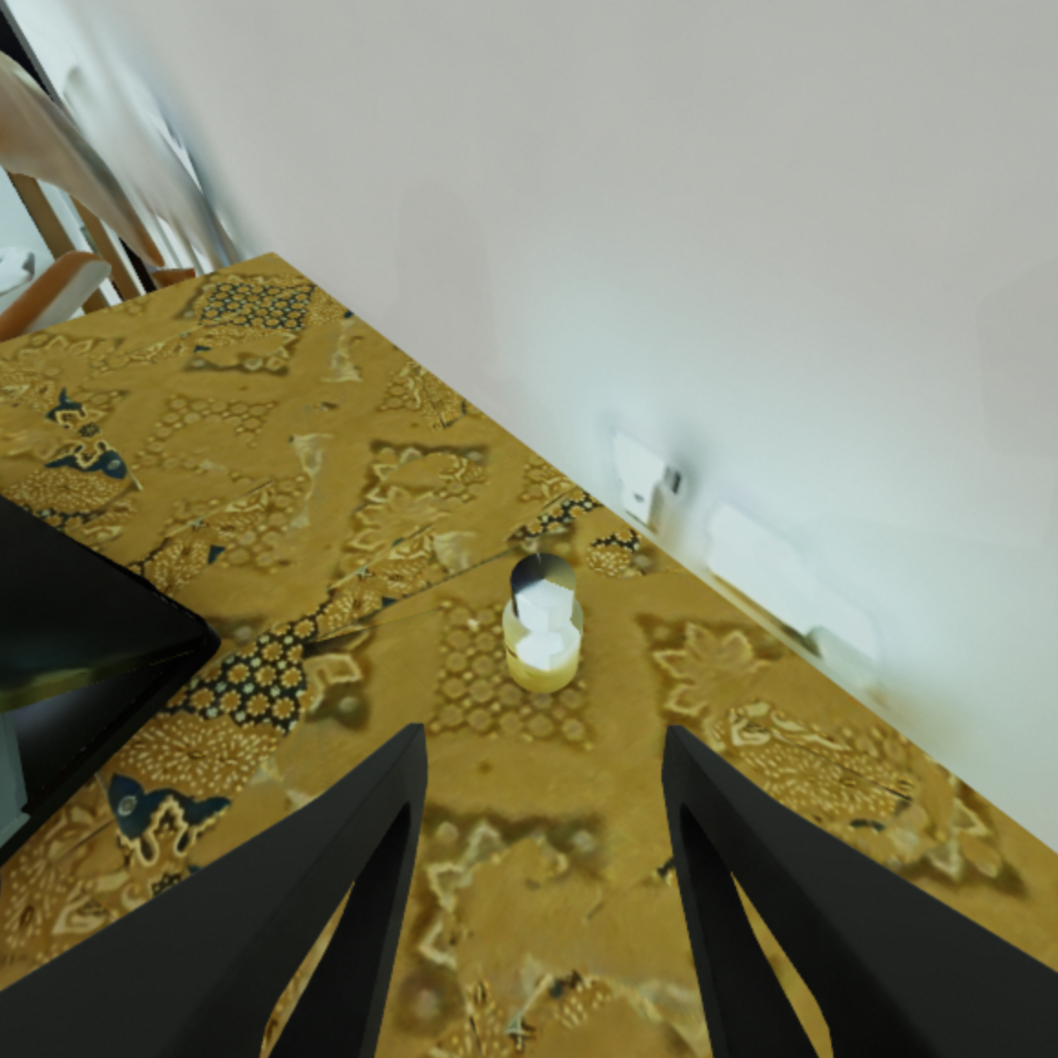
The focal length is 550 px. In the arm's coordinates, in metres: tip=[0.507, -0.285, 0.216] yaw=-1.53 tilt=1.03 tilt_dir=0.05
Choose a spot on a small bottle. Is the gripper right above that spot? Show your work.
Small bottle: at (536, 666)
Where the gripper would land: (543, 840)
Offset right in the picture ≈ -0.004 m
Offset up in the picture ≈ 0.058 m
Picture right, in the arm's axes = (cos(yaw), sin(yaw)) = (cos(-1.53), sin(-1.53)) = (0.041, -0.999)
Picture up, in the arm's axes = (-sin(yaw), cos(yaw)) = (0.999, 0.041)
Move = offset right × picture right + offset up × picture up = -0.004 × (0.041, -0.999) + 0.058 × (0.999, 0.041) = (0.058, 0.006) m
Target = tip + move = (0.507, -0.285) + (0.058, 0.006) = (0.565, -0.279) m
Distance to move = √(0.058² + 0.006²) = 0.058 m
Lined up (within 0.02 m)? 0.058 ≥ 0.02, so no
